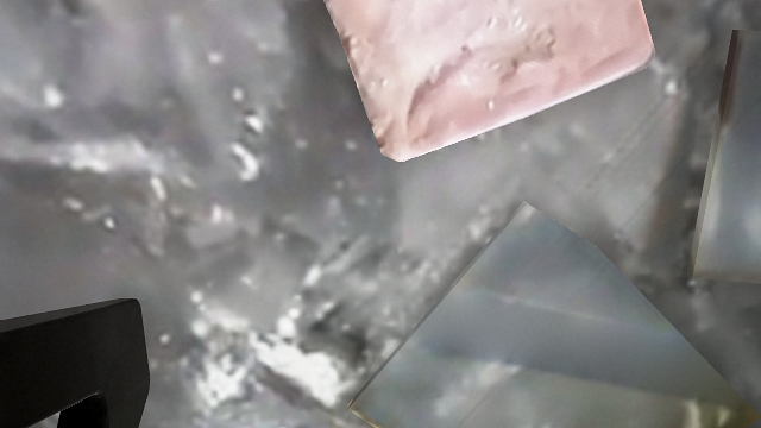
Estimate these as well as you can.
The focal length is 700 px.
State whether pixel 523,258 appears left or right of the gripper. right
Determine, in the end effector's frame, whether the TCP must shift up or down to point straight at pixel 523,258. down
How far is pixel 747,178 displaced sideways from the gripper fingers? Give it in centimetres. 8 centimetres to the right
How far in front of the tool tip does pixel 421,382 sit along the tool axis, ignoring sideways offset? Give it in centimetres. 7 centimetres
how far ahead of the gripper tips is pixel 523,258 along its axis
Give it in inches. 3 inches
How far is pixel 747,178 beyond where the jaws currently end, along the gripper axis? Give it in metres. 0.08 metres
